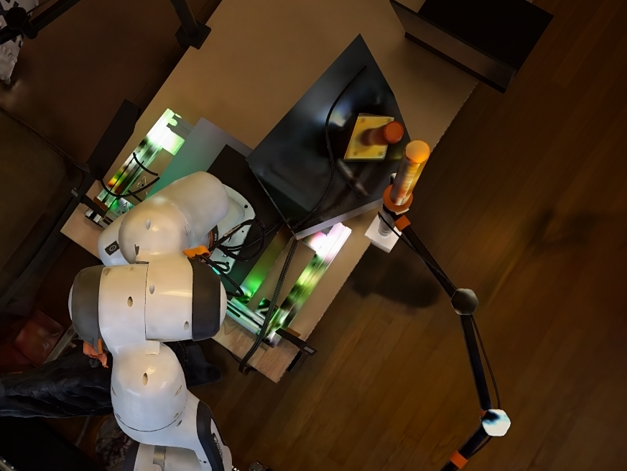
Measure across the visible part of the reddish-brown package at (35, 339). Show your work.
True size ~ 14.5 cm
Endpoints: (25, 355), (51, 318)
Size in the image = sqrt((51 - 25)**2 + (355 - 318)**2) = 45 px
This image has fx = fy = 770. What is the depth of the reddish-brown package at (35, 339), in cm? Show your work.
Depth = focal length * true size / size in the image = 770 * 14.5 / 45 = 248.1 cm
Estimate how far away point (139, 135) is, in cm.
183.3
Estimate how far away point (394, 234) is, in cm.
172.8
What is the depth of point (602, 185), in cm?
241.3
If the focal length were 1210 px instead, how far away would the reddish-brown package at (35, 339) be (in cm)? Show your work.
Depth = focal length * true size / size in the image = 1210 * 14.5 / 45 = 389.9 cm
